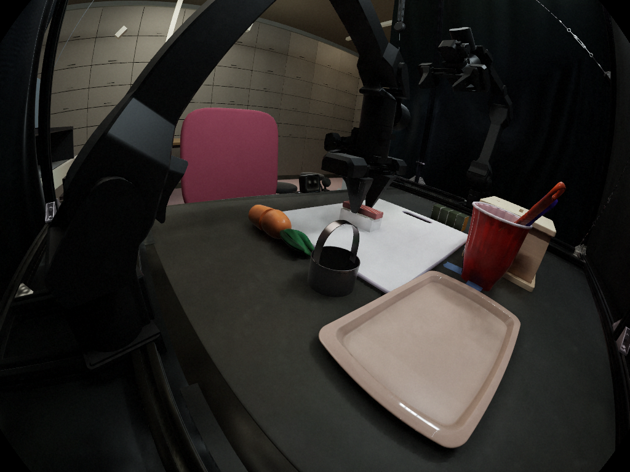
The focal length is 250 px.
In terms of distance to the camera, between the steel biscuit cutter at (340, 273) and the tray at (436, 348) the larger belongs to the steel biscuit cutter.
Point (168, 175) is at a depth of 128 mm.
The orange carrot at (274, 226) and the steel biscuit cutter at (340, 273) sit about 142 mm from each other.
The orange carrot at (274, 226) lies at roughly 357 mm from the camera.
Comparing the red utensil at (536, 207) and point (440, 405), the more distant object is the red utensil at (536, 207).
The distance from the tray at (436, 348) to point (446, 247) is 261 mm.
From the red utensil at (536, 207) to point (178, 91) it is 367 mm.
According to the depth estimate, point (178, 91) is 121 mm from the camera.
